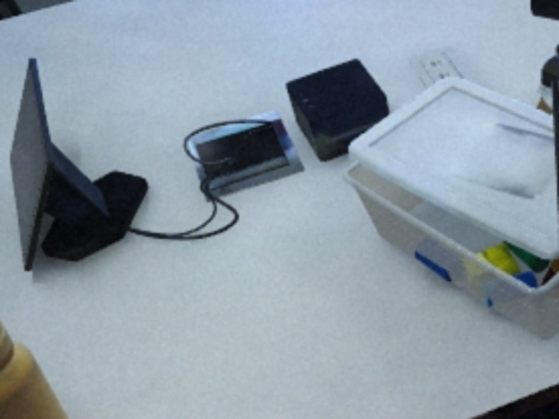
Roughly how far is the point at (x=487, y=217) from the black tablet display near (x=80, y=225) in the actual scene?

Around 1.9 feet.

Depth to the white lid near (x=436, y=138), please.

4.6 feet or so.

Estimate the camera's range to the point at (x=365, y=148).

The depth is 4.6 feet.

